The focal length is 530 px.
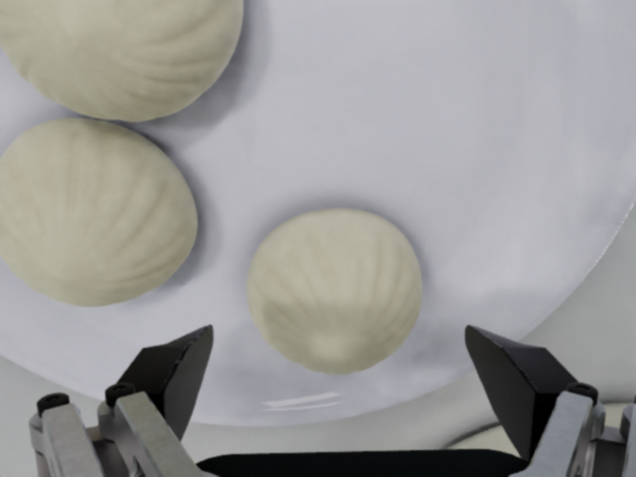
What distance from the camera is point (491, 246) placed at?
0.240 meters

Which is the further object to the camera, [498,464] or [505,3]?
[505,3]

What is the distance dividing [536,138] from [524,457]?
12.7 cm

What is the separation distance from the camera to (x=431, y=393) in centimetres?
31.3

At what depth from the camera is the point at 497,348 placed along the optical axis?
15.2 centimetres

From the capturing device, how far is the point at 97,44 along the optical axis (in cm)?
14.2

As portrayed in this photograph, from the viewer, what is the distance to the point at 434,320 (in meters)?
0.262

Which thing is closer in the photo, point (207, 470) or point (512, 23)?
point (207, 470)

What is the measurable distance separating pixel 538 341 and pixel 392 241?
0.126 metres

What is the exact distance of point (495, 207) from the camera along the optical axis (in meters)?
0.230

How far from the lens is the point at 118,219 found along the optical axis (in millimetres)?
188

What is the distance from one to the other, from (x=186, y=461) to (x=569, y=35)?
181 millimetres

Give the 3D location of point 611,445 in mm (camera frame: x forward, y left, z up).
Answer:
(115, -63, -45)

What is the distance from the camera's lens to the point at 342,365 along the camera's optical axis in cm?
21.4

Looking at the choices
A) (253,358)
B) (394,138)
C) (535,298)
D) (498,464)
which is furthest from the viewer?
(253,358)

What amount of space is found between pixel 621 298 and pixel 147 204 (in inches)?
9.18

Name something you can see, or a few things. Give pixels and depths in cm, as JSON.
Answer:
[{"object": "white steamed baozi", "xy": [325, 261], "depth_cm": 20.8}]

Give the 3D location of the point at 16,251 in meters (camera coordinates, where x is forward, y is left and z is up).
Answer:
(0.187, 0.106, -0.005)
